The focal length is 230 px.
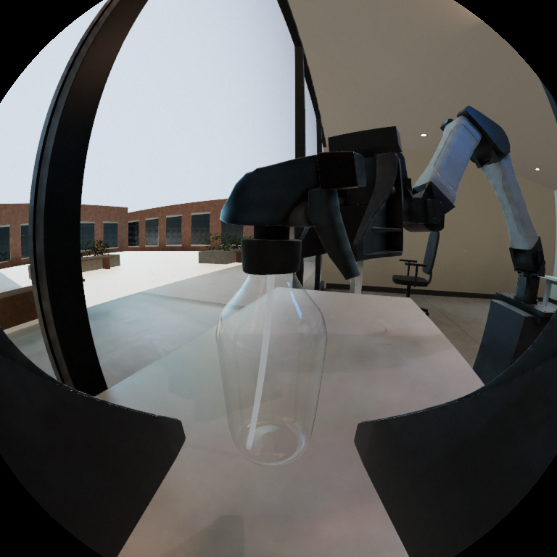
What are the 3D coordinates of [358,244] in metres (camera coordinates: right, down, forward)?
(0.057, -0.024, 0.153)

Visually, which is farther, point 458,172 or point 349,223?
point 458,172

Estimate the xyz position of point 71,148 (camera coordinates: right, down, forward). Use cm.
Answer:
(-21.7, -13.7, 13.8)

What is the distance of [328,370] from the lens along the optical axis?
25.2 centimetres

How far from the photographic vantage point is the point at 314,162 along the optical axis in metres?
0.09

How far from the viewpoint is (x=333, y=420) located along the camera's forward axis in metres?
0.17

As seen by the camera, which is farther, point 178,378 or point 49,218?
point 178,378

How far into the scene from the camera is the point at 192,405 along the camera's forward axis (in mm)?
181

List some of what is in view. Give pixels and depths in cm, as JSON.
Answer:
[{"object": "clear spray bottle", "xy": [280, 318], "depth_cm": 10.1}]

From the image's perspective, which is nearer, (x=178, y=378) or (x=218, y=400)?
(x=218, y=400)

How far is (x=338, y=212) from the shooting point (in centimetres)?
9.3

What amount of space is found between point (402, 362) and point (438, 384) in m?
0.06

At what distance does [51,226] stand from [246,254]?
21.3 cm

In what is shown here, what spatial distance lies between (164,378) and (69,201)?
0.723ft

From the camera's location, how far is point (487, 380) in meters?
0.34

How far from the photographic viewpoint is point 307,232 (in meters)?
0.19

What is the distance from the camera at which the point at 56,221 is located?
143 mm

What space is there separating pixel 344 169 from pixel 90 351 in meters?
0.30
